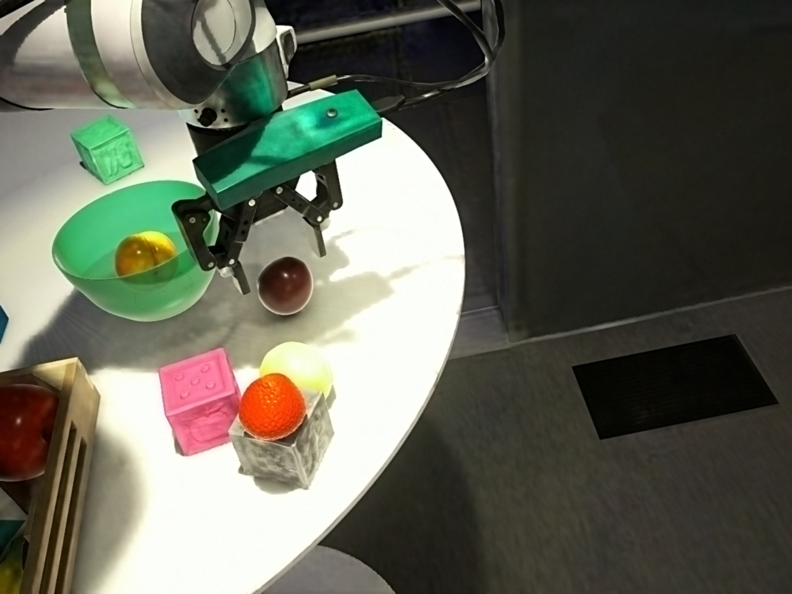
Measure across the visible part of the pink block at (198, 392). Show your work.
True size ≈ 7.4 cm
Edge pixels: (187, 358), (216, 445)
Apparent size = sqrt((216 - 187)^2 + (445 - 358)^2) = 92 px
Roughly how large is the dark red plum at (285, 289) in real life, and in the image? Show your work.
True size ≈ 5.2 cm
Edge pixels: (280, 258), (290, 314)
Apparent size = sqrt((290 - 280)^2 + (314 - 258)^2) = 57 px
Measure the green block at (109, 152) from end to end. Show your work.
True size ≈ 7.7 cm
Edge pixels: (94, 121), (122, 177)
Apparent size = sqrt((122 - 94)^2 + (177 - 121)^2) = 63 px
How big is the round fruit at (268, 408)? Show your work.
True size ≈ 4.6 cm
Edge pixels: (242, 426), (299, 390)
Apparent size = sqrt((299 - 242)^2 + (426 - 390)^2) = 67 px
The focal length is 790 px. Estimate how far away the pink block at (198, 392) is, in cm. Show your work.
Distance = focal length * true size / apparent size = 790 * 7.4 / 92 = 63.5 cm
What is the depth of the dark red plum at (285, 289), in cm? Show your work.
Distance = focal length * true size / apparent size = 790 * 5.2 / 57 = 72.1 cm
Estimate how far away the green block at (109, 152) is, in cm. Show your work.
Distance = focal length * true size / apparent size = 790 * 7.7 / 63 = 96.6 cm
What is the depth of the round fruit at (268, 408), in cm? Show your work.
Distance = focal length * true size / apparent size = 790 * 4.6 / 67 = 54.2 cm
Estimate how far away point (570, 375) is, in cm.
201.9
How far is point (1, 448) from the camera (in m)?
0.581
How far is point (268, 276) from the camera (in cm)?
71.3
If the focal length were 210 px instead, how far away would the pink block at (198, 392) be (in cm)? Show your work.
Distance = focal length * true size / apparent size = 210 * 7.4 / 92 = 16.9 cm
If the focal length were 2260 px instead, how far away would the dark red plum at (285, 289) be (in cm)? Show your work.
Distance = focal length * true size / apparent size = 2260 * 5.2 / 57 = 206.2 cm
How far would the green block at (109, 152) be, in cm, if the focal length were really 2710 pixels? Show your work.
Distance = focal length * true size / apparent size = 2710 * 7.7 / 63 = 331.2 cm
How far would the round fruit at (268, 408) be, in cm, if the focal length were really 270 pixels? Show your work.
Distance = focal length * true size / apparent size = 270 * 4.6 / 67 = 18.5 cm
